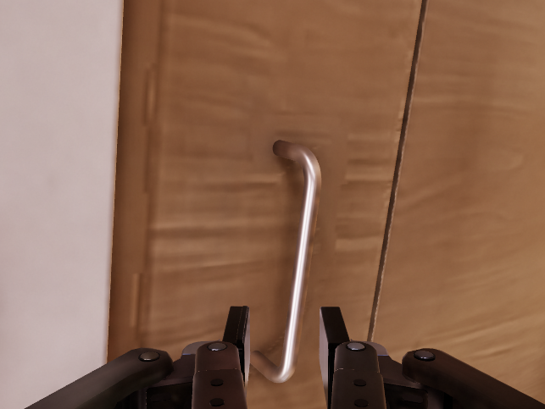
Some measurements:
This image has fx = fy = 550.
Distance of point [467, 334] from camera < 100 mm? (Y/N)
N.
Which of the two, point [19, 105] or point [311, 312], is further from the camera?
Point [311, 312].
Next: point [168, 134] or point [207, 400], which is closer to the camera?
Point [207, 400].
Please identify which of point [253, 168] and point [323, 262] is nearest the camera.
Point [253, 168].
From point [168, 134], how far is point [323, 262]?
106 mm.
